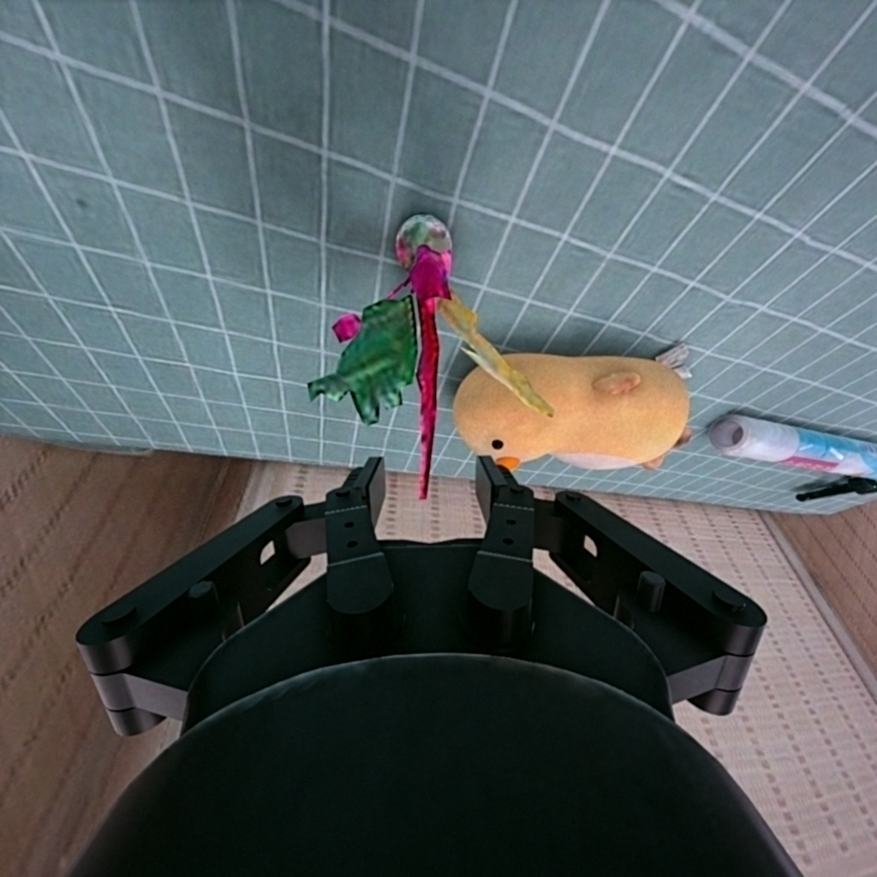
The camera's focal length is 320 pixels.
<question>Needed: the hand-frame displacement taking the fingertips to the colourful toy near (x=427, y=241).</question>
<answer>left: 1 mm; up: 124 mm; forward: 84 mm</answer>
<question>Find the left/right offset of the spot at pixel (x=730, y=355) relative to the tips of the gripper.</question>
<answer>right: 287 mm</answer>
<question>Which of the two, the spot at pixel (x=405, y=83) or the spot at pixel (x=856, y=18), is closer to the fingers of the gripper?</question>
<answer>the spot at pixel (x=405, y=83)</answer>
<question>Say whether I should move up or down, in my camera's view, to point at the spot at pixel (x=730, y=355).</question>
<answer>up</answer>
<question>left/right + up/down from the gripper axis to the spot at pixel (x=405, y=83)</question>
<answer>left: 11 mm; up: 185 mm</answer>
